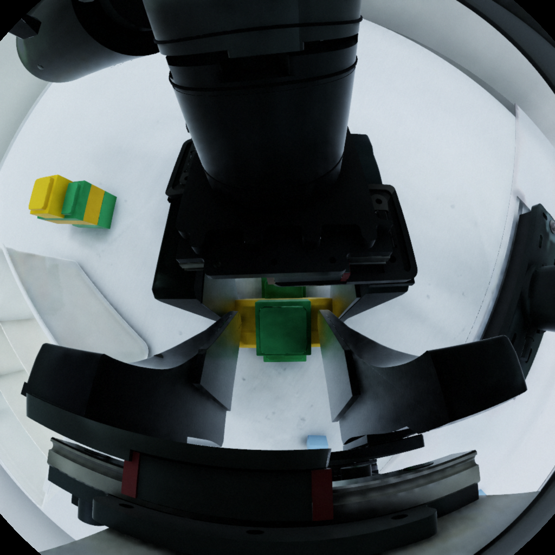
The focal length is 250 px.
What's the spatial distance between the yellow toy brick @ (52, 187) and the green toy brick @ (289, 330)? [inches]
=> 8 in.
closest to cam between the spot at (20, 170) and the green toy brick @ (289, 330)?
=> The green toy brick @ (289, 330).
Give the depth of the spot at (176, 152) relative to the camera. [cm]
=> 20 cm.
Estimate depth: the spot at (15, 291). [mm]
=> 139 mm.
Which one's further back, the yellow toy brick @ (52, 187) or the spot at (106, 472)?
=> The yellow toy brick @ (52, 187).
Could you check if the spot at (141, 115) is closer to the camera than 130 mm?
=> No.
